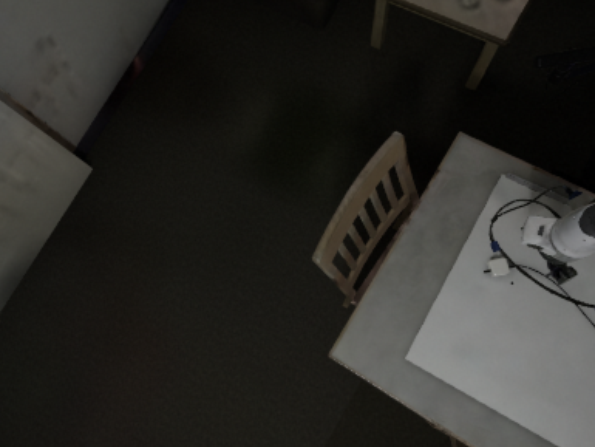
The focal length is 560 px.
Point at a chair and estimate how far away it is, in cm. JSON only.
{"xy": [354, 203], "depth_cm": 154.6}
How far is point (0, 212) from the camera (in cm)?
225.7
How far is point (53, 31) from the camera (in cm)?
213.9
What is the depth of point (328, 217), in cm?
242.4
